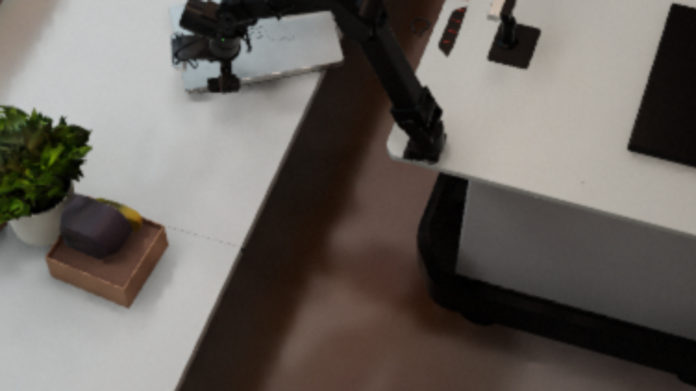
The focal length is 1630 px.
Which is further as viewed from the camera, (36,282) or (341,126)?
(341,126)

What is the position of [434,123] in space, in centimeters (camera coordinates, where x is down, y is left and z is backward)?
(-13.6, -16.3, -308.1)

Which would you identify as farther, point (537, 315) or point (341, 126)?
point (341, 126)

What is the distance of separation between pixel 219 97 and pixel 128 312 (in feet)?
1.68

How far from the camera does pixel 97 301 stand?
2969 mm

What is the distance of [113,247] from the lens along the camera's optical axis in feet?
9.59

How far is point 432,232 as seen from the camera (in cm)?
373.8

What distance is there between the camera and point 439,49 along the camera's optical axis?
3.29 metres

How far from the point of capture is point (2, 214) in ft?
9.44

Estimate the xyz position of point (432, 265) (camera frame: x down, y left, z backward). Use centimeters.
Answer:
(15.9, -19.1, -371.0)

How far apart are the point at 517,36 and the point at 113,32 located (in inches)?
32.46

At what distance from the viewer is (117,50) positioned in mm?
3305

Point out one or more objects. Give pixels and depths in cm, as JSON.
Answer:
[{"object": "potted plant", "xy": [19, 171], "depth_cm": 284.4}, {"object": "low carton", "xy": [97, 286], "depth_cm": 294.2}]

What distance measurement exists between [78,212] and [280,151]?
1.430 ft

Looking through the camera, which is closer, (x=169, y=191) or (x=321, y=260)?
(x=169, y=191)

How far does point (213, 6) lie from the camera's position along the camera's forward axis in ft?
9.83

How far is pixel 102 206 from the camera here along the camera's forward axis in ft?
9.61

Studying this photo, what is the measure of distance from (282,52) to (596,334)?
0.97 metres
